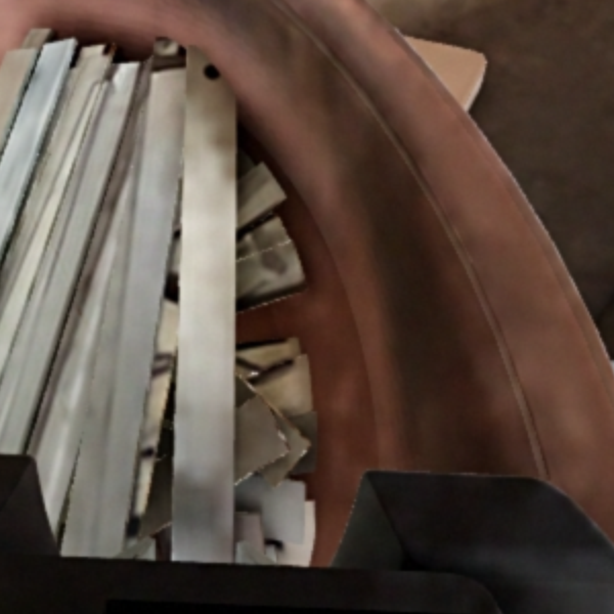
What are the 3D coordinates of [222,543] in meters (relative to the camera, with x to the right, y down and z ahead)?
(-0.030, 0.074, 0.158)

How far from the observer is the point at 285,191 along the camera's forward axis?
18.0cm

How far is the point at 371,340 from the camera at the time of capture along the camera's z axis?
0.502 ft

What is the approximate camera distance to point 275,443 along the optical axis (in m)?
0.160

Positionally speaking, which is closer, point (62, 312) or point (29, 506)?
point (29, 506)

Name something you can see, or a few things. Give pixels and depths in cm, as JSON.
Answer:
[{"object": "metal strip", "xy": [195, 488], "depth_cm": 15.6}]

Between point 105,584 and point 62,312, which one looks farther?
point 62,312

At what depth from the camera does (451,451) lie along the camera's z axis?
0.389 feet

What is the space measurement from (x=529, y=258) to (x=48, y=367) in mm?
151

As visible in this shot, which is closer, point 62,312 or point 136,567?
point 136,567

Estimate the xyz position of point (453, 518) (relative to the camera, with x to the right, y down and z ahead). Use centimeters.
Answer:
(1.1, 1.8, 4.7)

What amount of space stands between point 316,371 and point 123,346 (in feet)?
0.235

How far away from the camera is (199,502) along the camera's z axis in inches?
6.14

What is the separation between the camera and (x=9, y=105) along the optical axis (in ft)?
0.583

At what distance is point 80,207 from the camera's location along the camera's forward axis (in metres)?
0.170

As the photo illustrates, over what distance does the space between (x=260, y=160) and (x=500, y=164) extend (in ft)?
0.353

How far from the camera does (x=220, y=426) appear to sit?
16.0cm
